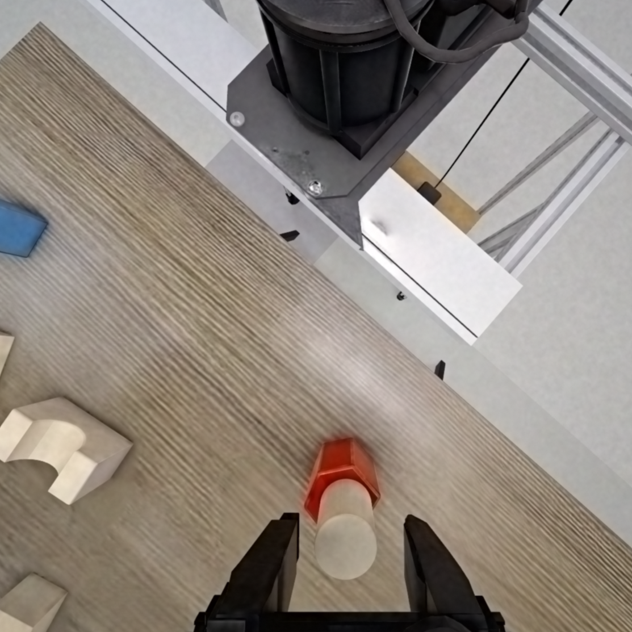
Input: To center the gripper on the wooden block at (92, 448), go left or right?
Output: Should be left.
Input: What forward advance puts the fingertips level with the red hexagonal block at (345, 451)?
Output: I'd say 43 mm.
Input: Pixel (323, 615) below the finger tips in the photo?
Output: Yes.
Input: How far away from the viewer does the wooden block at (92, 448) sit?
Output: Estimated at 172 mm.
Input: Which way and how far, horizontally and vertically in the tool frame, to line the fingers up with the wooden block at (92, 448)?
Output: The gripper should go 161 mm to the left and 26 mm up.
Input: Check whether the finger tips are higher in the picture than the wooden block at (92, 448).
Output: No.
